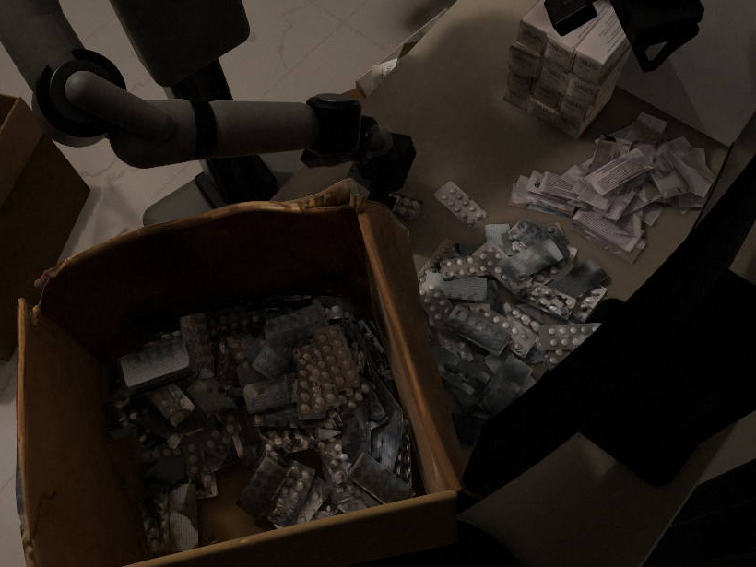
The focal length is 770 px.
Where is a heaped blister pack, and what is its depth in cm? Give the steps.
Location: (490, 342)
Opposite edges: (450, 314), (505, 345)
Size in the image = √((505 - 450)² + (345 - 314)²) = 63 px
Real size ≈ 8.0 cm
Distance from the camera = focal length × real size / size in the image = 770 × 8.0 / 63 = 97.8 cm
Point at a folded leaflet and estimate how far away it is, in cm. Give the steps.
Location: (625, 169)
Opposite edges: (591, 186), (646, 156)
Size in the image = √((646 - 591)² + (186 - 156)²) = 63 px
Real size ≈ 8.5 cm
Distance from the camera = focal length × real size / size in the image = 770 × 8.5 / 63 = 103.9 cm
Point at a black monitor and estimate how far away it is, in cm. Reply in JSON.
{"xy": [662, 353], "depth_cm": 72.9}
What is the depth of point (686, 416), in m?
0.927
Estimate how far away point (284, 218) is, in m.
0.817
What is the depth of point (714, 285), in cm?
70.8
